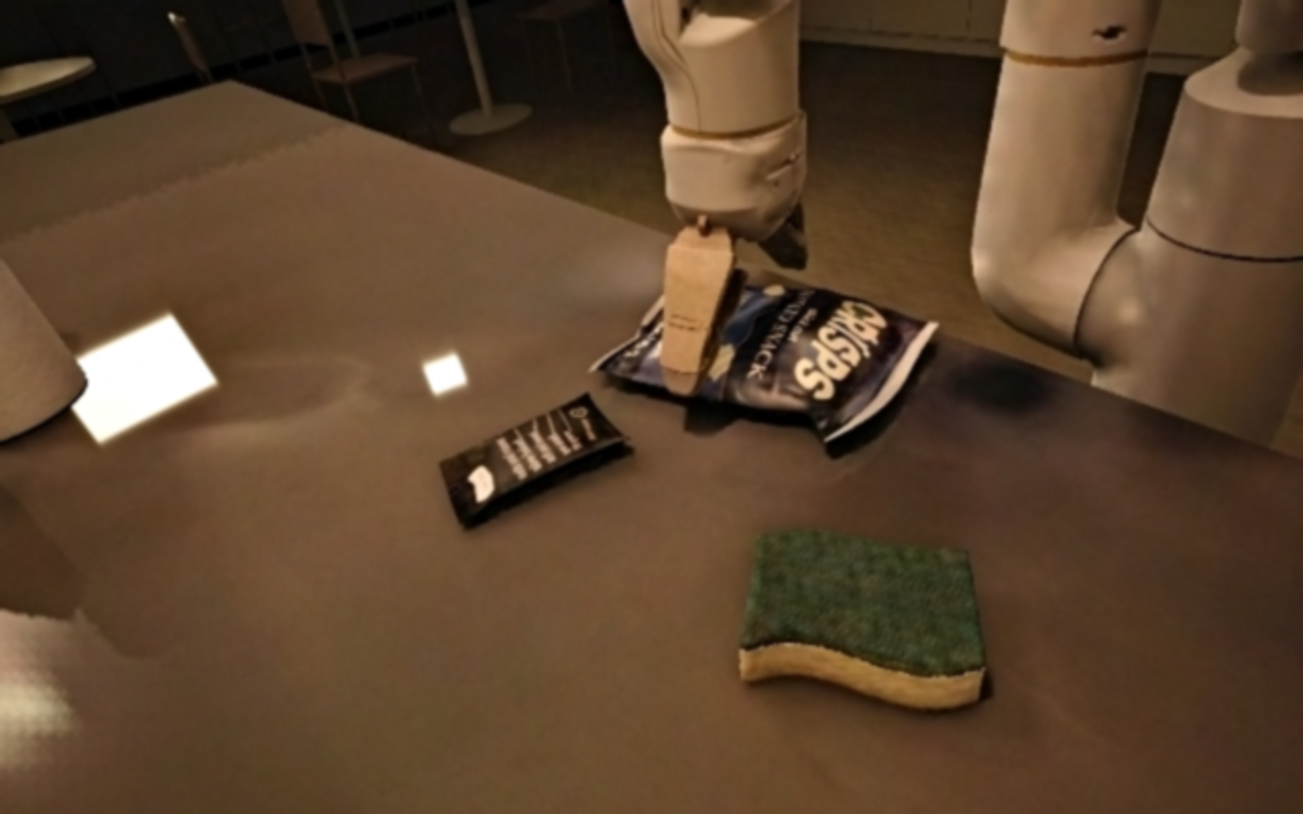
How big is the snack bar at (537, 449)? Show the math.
Physical size ≈ 11.7 cm
Endpoints: (448, 493), (606, 417)
Apparent size = √((606 - 448)² + (493 - 417)²) = 175 px
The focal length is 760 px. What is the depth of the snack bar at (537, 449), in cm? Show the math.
Distance = focal length · physical size / apparent size = 760 · 11.7 / 175 = 50.8 cm
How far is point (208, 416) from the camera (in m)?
0.614
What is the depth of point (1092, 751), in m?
0.317
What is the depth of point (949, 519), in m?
0.426
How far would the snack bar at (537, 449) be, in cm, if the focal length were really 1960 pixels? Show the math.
Distance = focal length · physical size / apparent size = 1960 · 11.7 / 175 = 131.0 cm
